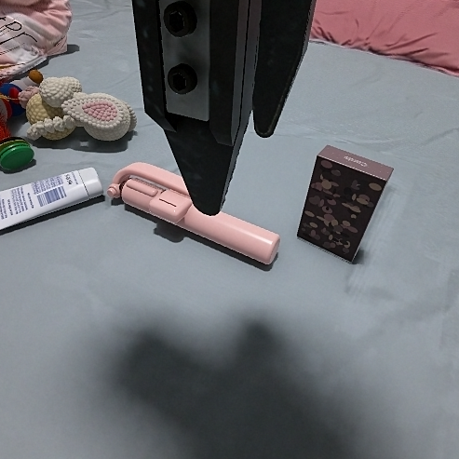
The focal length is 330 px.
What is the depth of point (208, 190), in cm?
8.9
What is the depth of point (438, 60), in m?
0.91
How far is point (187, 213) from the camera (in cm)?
28.7
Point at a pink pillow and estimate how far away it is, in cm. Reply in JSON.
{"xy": [410, 23], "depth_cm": 94.1}
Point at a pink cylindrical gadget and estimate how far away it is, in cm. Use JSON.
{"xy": [168, 202], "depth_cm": 28.1}
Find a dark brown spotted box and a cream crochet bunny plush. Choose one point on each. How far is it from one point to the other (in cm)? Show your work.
Dark brown spotted box: pixel (338, 208), depth ~ 26.8 cm
Cream crochet bunny plush: pixel (53, 109), depth ~ 38.0 cm
Gap across the image ~ 32.1 cm
Depth gap = 38.0 - 26.8 = 11.2 cm
Distance = sqrt(gap across the image**2 + depth gap**2) = sqrt(32.1**2 + 11.2**2) = 34.0 cm
